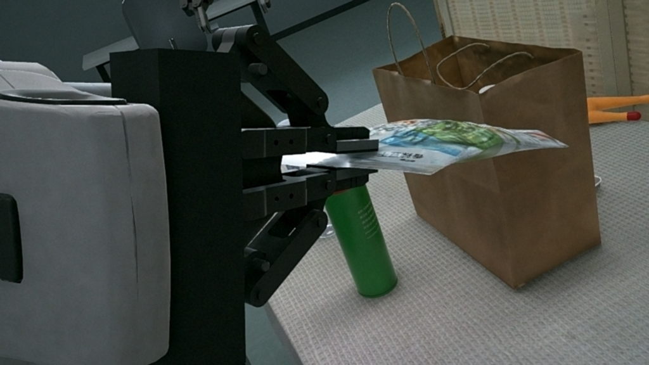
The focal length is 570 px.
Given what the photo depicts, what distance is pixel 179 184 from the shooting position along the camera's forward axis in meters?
0.14

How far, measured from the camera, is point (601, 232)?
821mm

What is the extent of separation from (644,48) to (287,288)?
2.657ft

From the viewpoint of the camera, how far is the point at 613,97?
43.08 inches

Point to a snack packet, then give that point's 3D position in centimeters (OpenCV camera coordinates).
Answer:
(456, 144), at (7.4, -2.1, 31.6)

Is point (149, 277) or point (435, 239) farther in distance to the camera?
point (435, 239)

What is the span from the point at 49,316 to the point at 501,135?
278 millimetres

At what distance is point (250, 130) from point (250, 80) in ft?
0.09

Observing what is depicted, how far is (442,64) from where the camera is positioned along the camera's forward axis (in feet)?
3.06

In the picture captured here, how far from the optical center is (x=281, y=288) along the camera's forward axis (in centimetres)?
96.3

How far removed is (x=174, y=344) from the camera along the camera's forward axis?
149 mm

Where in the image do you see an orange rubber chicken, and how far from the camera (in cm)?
(610,116), 106.9 cm

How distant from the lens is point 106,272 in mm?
124

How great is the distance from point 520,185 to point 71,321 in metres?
0.66

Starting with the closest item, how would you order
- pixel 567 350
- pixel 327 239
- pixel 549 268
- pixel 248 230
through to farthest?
1. pixel 248 230
2. pixel 567 350
3. pixel 549 268
4. pixel 327 239

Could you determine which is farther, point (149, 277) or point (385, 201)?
point (385, 201)

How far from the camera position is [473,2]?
137.5cm

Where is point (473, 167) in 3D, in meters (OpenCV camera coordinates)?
(0.196, -0.020, 0.743)

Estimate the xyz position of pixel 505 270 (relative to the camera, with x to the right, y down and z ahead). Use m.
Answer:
(0.247, 0.120, 0.773)
